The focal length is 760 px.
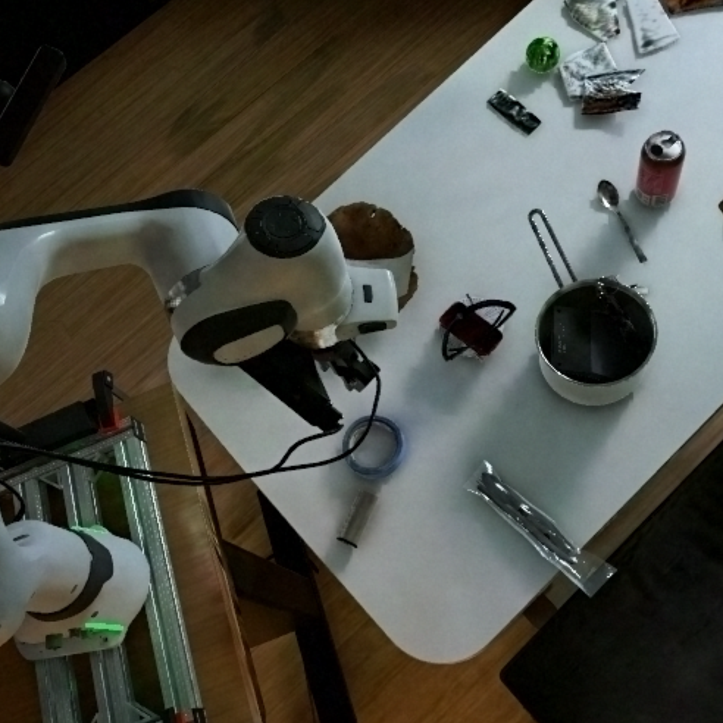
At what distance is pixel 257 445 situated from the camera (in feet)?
4.129

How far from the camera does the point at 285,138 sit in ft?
8.039

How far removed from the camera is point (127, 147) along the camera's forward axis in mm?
2590

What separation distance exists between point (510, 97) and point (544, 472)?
0.697m

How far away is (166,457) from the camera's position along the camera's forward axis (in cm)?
126.9

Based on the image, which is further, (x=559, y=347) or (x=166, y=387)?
(x=166, y=387)

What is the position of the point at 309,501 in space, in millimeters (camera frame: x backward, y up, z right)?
(-1201, -221, -82)

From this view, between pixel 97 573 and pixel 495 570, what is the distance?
0.553m

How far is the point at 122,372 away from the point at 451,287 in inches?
51.05

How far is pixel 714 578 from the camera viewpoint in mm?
1212

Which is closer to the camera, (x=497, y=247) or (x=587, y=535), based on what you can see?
(x=587, y=535)

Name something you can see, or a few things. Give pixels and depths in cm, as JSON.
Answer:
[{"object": "wrapped black utensil", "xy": [554, 550], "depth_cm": 106.9}, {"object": "silver pot", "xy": [585, 393], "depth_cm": 109.5}, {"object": "blue tape ring", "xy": [401, 447], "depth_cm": 117.2}, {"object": "red can", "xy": [654, 182], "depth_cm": 118.9}]

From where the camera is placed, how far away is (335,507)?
46.74 inches

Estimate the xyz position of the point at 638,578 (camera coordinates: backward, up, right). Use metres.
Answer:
(-1.239, -0.357, 0.457)

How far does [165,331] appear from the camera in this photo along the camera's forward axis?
2274 millimetres

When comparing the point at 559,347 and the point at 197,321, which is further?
the point at 559,347

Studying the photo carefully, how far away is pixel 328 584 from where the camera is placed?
1862 mm

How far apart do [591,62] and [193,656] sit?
1.204 m
